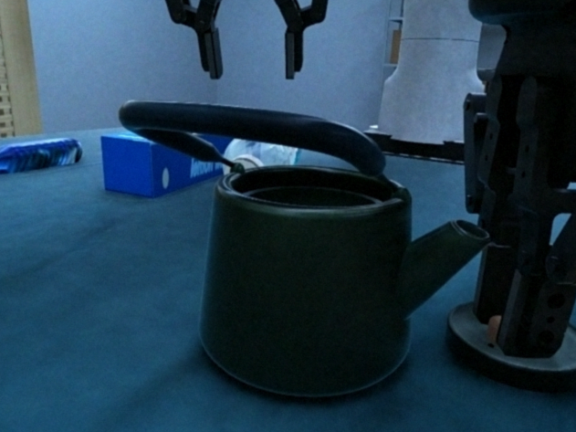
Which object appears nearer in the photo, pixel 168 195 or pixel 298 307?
pixel 298 307

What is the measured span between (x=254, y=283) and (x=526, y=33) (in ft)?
0.451

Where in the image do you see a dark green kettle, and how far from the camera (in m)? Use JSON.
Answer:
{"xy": [349, 291], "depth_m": 0.157}

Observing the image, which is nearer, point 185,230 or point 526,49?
point 526,49

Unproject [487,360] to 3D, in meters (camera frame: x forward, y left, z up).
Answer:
(0.181, -0.077, -0.055)

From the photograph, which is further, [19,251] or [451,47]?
[451,47]

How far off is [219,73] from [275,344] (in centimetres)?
30.1

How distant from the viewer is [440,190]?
1.584ft

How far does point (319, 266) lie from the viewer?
0.504 ft

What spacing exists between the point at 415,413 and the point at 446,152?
564mm

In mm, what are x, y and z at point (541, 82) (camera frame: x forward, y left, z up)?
(155, -83, 44)

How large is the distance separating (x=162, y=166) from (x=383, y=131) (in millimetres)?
417

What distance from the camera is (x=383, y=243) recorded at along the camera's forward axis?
0.525 feet

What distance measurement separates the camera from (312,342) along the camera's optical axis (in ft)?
0.520

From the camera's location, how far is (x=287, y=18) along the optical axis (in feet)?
1.213

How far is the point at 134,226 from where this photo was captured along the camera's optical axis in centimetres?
33.7

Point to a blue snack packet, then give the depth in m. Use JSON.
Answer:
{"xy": [36, 157], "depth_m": 0.484}

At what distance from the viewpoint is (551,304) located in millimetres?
174

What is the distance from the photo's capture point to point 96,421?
0.153m
